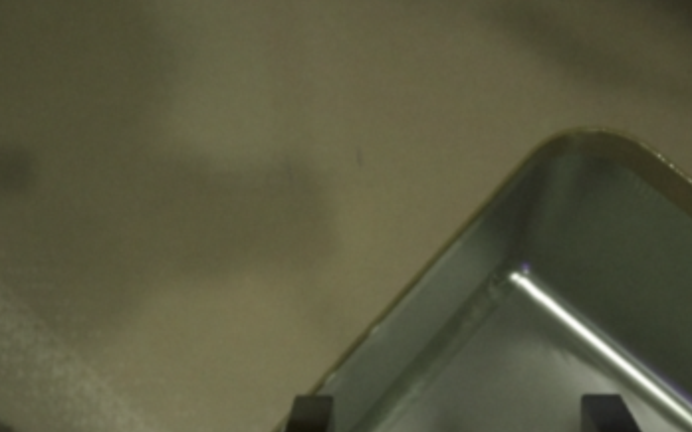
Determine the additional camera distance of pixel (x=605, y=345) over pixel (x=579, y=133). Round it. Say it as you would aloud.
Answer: Six inches
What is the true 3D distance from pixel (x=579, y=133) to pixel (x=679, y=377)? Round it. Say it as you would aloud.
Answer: Eight inches
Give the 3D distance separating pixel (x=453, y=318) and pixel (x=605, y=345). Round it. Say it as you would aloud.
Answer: Three inches
